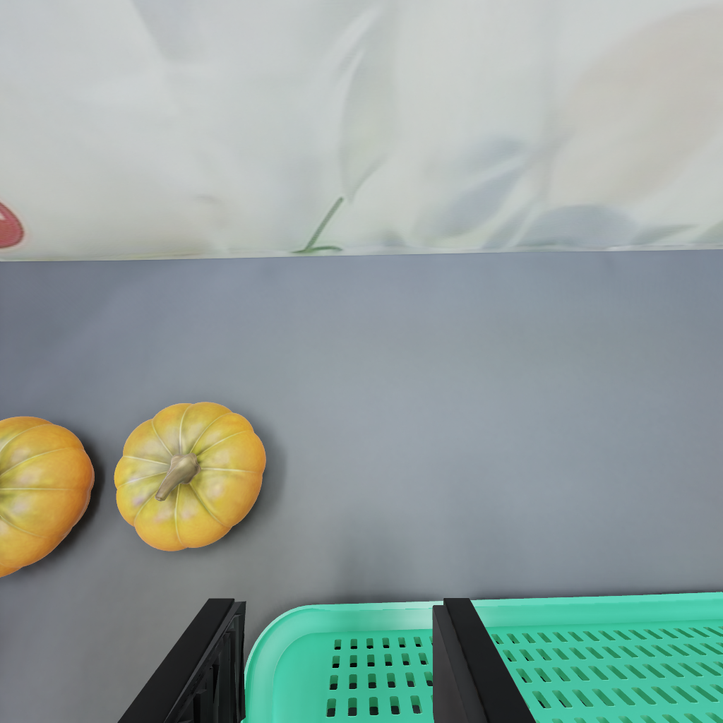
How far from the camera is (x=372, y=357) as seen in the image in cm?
28.4

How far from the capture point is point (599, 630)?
213mm

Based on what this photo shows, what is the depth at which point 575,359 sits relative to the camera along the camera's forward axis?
0.939 feet

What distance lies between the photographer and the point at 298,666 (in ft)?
0.630

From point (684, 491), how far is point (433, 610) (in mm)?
243

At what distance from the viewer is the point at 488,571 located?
0.772 ft

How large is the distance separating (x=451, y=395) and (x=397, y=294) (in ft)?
0.279

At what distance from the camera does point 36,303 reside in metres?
0.293

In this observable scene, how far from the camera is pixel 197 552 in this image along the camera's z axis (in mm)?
236

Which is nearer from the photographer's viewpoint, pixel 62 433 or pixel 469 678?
pixel 469 678

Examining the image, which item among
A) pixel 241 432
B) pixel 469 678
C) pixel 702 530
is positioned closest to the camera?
pixel 469 678

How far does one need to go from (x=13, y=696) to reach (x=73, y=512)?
97 millimetres

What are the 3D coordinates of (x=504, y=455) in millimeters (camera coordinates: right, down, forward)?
(91, 60, 260)

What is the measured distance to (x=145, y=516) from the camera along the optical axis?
198 millimetres

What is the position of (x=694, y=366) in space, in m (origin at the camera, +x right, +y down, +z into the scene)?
(0.234, 0.003, 0.286)

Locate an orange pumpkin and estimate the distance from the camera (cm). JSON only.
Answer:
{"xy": [174, 496], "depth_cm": 20.2}

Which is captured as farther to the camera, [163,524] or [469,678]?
[163,524]

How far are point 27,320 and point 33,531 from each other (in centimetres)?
16.2
